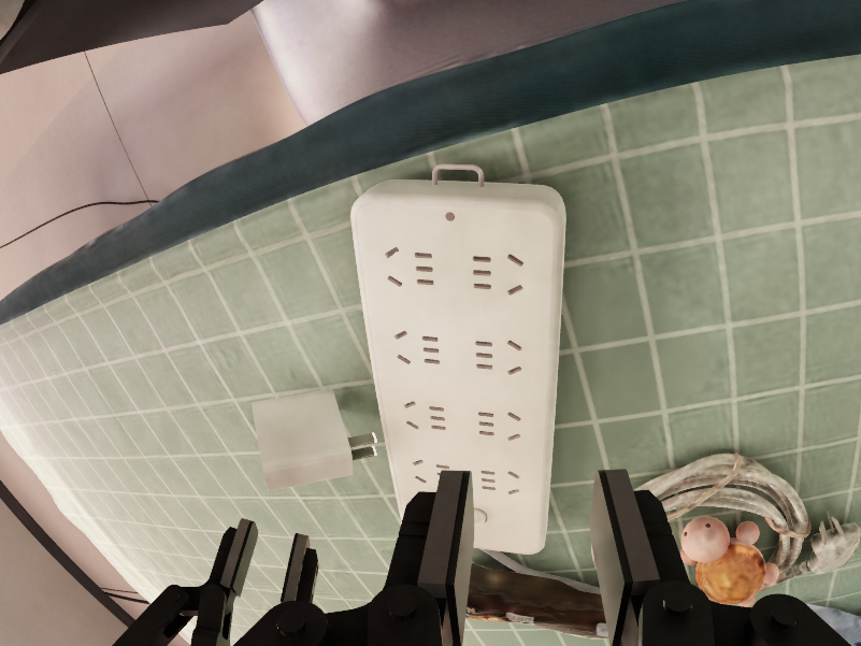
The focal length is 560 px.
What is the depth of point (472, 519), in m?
0.13
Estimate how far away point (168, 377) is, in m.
0.35
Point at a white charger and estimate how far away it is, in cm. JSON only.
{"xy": [313, 434], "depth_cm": 28.8}
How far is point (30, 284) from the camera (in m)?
0.34
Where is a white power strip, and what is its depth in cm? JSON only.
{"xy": [479, 303], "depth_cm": 24.3}
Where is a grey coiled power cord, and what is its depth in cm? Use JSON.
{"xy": [731, 465], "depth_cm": 29.7}
